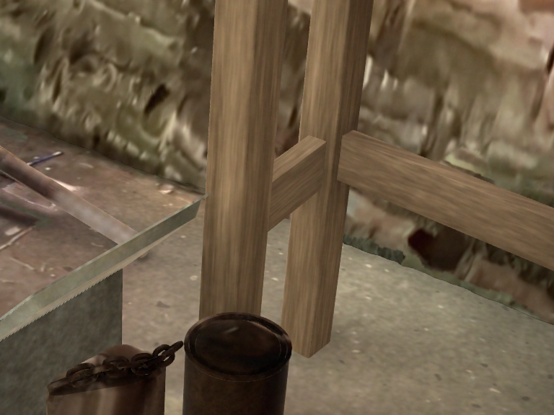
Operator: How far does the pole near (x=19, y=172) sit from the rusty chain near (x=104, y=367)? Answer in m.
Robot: 0.65 metres
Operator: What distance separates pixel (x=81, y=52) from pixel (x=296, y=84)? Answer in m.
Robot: 0.37 metres
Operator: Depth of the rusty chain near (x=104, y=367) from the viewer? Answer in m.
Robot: 0.97 metres
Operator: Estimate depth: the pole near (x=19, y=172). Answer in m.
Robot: 1.55 metres
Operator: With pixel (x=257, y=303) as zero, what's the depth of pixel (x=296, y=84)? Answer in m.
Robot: 0.42 metres
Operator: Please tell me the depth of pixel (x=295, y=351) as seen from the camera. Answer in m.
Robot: 1.36 metres
